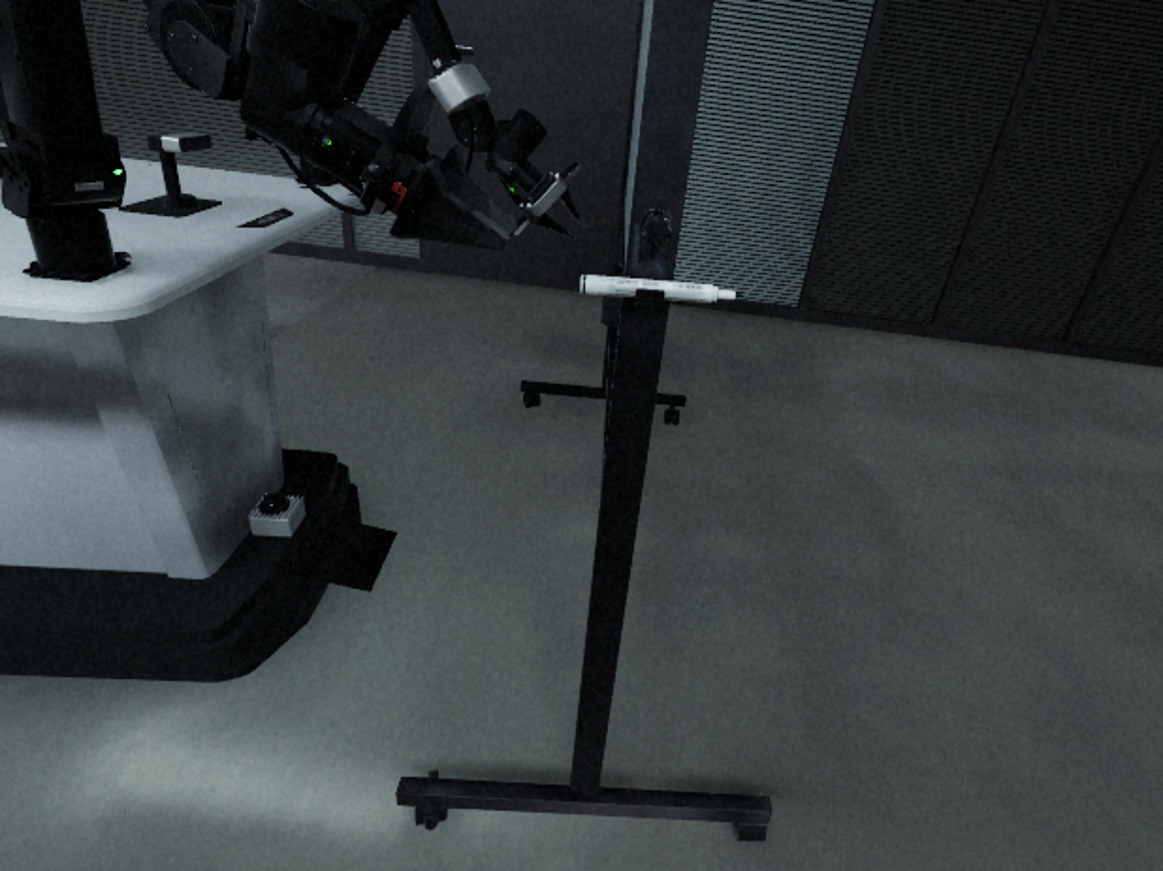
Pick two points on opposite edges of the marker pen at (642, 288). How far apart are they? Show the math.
Actual span: about 13.5 cm
Edge pixels: (579, 284), (743, 295)
Span in the image = sqrt((743 - 579)^2 + (295 - 284)^2) = 164 px
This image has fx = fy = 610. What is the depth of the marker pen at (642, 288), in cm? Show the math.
Depth = focal length * actual span / span in the image = 610 * 13.5 / 164 = 50.2 cm
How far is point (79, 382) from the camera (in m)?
0.88
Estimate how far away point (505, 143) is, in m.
1.04
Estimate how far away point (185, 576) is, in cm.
104.2
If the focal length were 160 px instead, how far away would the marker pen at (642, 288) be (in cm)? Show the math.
Depth = focal length * actual span / span in the image = 160 * 13.5 / 164 = 13.2 cm
